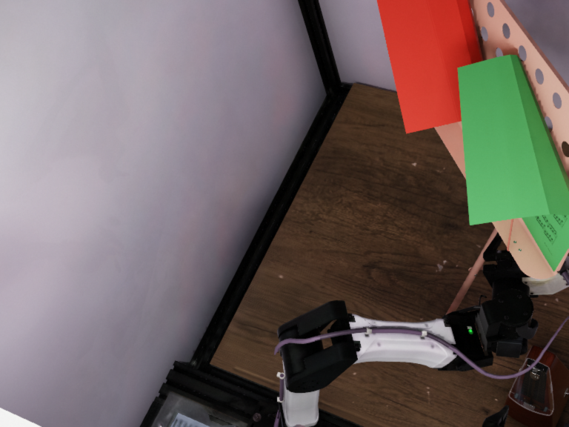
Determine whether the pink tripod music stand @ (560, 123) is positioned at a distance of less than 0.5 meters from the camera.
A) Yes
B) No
B) No
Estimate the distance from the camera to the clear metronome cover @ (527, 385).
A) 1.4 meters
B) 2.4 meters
A) 1.4 meters
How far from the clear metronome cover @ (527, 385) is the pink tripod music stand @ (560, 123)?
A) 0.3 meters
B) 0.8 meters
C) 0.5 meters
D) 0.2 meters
C) 0.5 meters
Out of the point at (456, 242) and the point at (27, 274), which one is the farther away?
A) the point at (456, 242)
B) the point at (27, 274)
A) the point at (456, 242)
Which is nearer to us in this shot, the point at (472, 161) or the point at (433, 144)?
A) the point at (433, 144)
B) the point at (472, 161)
B) the point at (472, 161)
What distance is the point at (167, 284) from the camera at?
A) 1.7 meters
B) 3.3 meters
A) 1.7 meters
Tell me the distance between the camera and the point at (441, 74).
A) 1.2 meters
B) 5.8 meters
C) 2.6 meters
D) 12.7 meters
A) 1.2 meters
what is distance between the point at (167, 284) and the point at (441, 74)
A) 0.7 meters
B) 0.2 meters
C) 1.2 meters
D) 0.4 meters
A) 0.7 meters
